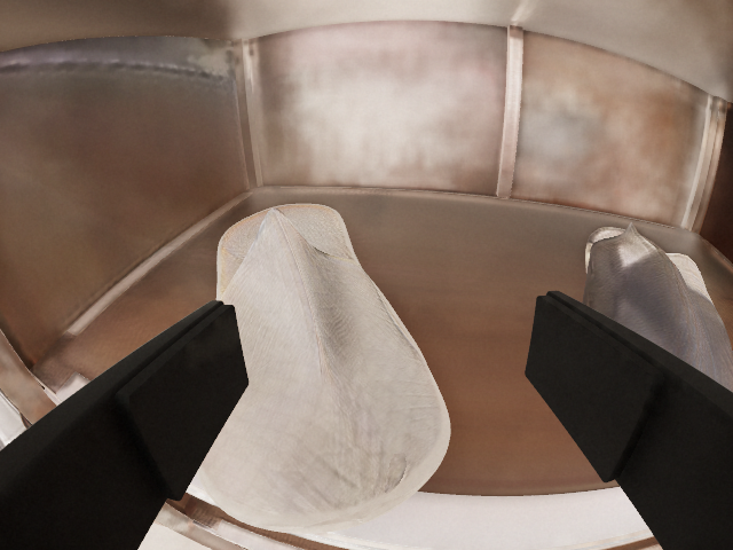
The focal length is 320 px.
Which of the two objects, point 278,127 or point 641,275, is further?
point 278,127

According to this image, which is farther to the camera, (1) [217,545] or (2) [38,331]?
(1) [217,545]

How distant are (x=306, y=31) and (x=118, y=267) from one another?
0.367 m

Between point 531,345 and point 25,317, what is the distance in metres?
0.309

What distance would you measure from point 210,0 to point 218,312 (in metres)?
0.273

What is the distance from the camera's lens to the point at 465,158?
0.395 m

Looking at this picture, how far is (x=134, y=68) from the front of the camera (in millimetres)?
207

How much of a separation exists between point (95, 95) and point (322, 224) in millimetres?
249

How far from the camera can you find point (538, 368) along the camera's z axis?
67 millimetres

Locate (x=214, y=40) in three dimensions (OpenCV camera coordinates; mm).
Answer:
(-197, -304, 305)

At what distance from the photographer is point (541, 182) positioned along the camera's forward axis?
38.6cm

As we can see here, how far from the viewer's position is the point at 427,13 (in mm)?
272

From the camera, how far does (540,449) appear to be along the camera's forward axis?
0.115 m

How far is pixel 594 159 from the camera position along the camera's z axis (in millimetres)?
346

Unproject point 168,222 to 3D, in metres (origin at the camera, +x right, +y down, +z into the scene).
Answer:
(-0.219, -0.058, 0.306)

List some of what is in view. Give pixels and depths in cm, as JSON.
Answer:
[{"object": "light grey slipper", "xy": [360, 416], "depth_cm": 10.4}]

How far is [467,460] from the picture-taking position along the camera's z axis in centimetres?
11.7

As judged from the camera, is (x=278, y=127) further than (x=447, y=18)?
Yes
